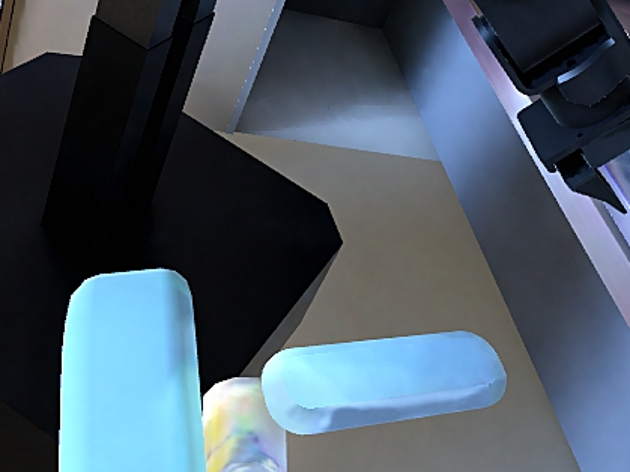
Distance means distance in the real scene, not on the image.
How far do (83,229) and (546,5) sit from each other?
818 mm

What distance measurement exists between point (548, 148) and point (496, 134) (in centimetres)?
137.1

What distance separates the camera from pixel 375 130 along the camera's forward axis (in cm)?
211.4

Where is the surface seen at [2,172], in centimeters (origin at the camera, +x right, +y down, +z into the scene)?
(-44.4, -9.5, 124.9)

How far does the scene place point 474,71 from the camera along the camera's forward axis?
2.009 m

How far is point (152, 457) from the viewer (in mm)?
446

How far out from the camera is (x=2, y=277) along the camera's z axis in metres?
1.129

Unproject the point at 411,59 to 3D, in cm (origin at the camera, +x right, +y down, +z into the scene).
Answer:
(26.5, -48.6, 230.9)

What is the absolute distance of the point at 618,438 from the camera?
1506 millimetres

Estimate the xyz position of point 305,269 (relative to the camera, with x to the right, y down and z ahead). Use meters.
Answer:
(-0.012, 0.047, 1.326)

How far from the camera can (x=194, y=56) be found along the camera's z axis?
1101 millimetres

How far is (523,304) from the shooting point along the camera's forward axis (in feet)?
5.820

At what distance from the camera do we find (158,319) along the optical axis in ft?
1.609

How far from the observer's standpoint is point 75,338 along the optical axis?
482 mm
